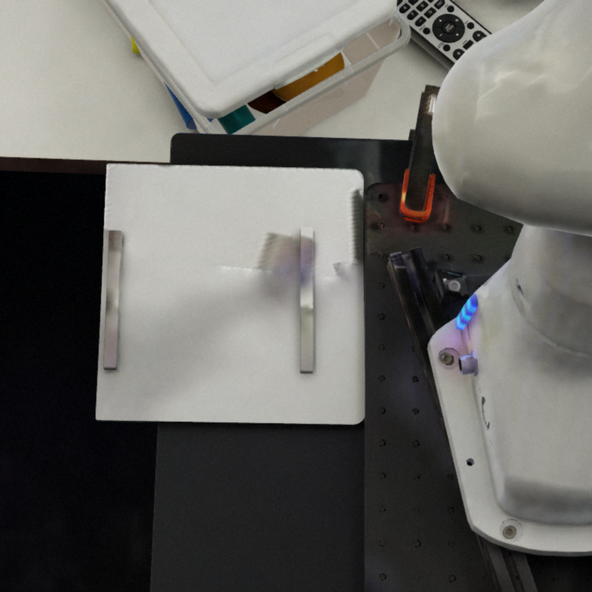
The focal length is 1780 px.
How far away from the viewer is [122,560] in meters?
2.213

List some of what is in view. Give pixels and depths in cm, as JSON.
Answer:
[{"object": "flat white board", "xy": [200, 293], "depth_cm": 138.0}]

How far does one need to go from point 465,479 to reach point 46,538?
3.447 feet

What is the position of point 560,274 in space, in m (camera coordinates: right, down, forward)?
(0.164, -0.013, 1.106)

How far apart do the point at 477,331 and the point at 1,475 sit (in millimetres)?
1125

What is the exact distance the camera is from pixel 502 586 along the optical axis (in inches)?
49.89

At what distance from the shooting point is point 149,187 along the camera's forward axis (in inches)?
55.61

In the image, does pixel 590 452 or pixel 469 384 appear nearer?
pixel 590 452

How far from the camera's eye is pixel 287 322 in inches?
54.05

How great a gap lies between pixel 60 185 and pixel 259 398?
111.4cm

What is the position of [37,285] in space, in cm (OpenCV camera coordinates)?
(-34.0, -1.4, 234.6)

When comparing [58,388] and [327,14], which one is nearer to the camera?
[327,14]

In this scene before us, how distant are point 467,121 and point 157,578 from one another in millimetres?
482

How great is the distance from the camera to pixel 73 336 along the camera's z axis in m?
2.321

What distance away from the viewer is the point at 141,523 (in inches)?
87.85

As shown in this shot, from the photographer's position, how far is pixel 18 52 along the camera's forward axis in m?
1.624

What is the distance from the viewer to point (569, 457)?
1.216 metres

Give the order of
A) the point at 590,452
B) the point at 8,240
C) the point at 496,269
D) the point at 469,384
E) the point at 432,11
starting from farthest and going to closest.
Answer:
the point at 8,240 → the point at 432,11 → the point at 496,269 → the point at 469,384 → the point at 590,452
